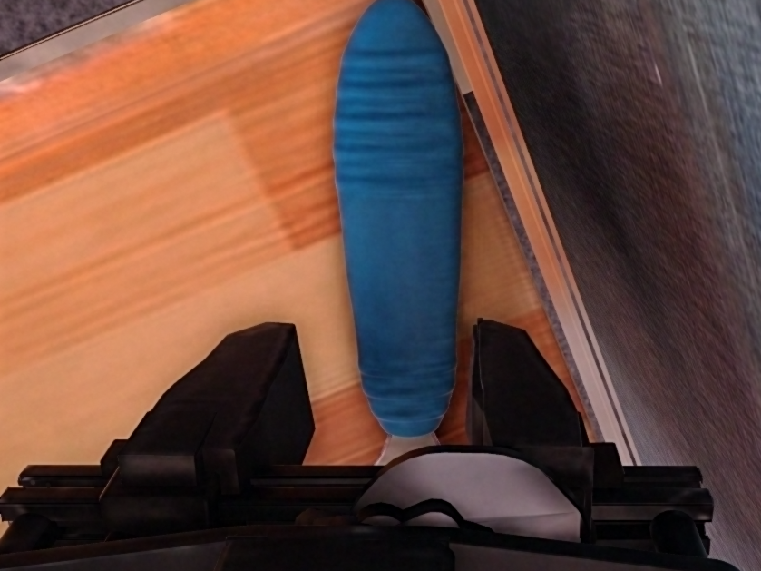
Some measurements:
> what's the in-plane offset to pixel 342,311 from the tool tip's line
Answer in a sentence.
In its own frame, the gripper should go toward pixel 342,311 by 1.1 centimeters left and 0.6 centimeters up.
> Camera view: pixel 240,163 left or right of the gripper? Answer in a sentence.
With the gripper as reference, pixel 240,163 sits to the left.
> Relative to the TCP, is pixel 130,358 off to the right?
no
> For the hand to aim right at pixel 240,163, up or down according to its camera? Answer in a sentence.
As shown by the wrist cam, the gripper reaches pixel 240,163 in aim by moving up.
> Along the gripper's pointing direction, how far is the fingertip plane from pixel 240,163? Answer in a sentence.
Counting only the direction the gripper points, pixel 240,163 is ahead of the jaw tips by 1.5 centimeters.
